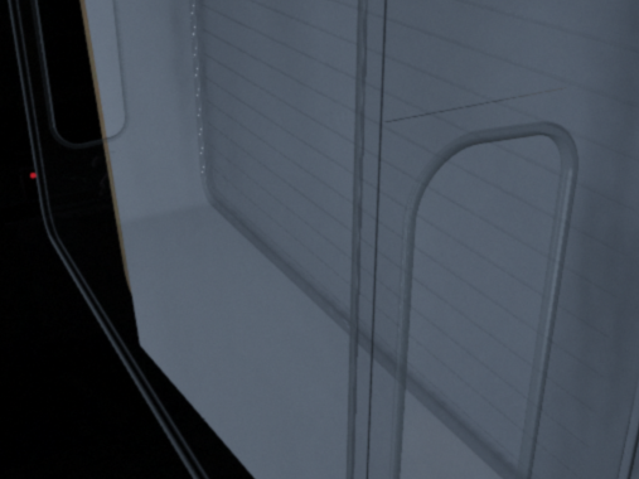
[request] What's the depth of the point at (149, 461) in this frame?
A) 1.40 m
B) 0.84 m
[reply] A) 1.40 m
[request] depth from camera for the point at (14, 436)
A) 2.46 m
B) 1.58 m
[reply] B) 1.58 m
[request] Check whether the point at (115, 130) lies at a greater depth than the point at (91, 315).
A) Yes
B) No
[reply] B) No
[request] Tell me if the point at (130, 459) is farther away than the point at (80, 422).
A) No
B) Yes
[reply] A) No
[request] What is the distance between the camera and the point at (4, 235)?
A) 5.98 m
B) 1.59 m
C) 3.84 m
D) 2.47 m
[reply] B) 1.59 m
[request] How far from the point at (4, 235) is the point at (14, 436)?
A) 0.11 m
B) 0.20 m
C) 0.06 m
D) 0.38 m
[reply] D) 0.38 m
